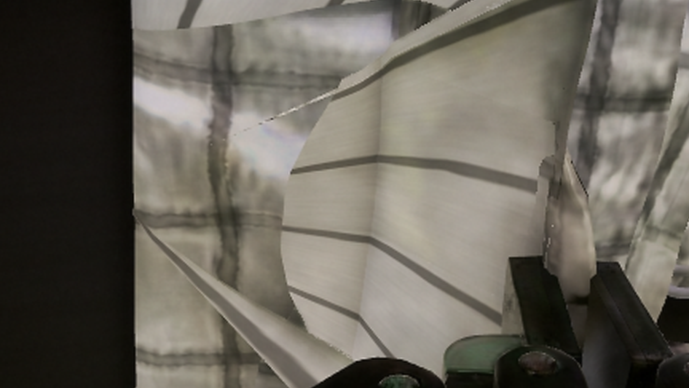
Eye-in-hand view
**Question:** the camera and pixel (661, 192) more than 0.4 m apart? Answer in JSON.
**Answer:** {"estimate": false}

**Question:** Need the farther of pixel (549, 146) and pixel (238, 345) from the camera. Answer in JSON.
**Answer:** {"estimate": "pixel (238, 345)"}

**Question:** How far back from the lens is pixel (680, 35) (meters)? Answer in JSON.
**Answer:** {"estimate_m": 0.190}

